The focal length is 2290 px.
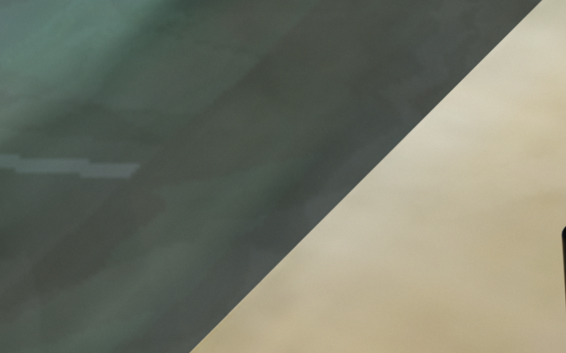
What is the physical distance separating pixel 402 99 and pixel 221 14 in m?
0.064

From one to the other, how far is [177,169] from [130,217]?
0.019 meters

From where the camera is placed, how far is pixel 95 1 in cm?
63.2

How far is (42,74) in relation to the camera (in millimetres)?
611

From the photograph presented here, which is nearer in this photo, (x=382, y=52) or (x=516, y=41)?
(x=516, y=41)

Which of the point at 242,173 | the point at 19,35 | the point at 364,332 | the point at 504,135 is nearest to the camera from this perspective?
the point at 364,332

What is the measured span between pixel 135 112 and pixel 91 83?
1.9 centimetres

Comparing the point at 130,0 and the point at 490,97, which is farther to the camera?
the point at 130,0

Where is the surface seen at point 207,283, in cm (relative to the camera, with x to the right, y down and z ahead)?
(-1.8, 2.5, 54.4)

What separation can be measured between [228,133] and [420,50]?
0.056m

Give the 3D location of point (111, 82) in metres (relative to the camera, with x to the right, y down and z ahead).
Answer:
(-0.045, -0.025, 0.604)

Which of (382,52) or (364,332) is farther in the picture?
(382,52)

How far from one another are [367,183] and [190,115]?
191mm

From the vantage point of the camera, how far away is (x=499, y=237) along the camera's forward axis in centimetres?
38.8

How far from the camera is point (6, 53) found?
0.621 meters

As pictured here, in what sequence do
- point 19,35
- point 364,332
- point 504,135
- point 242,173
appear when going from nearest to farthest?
point 364,332, point 504,135, point 242,173, point 19,35

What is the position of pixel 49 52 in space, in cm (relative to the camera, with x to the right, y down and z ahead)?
(-6.3, -3.4, 61.8)

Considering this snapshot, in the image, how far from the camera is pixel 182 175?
1.880 ft

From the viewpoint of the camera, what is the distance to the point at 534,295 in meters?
0.377

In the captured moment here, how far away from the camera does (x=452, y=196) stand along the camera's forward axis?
15.65 inches

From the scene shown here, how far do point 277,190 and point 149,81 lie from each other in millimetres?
58

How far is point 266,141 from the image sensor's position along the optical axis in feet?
1.896

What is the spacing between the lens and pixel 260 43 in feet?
1.990
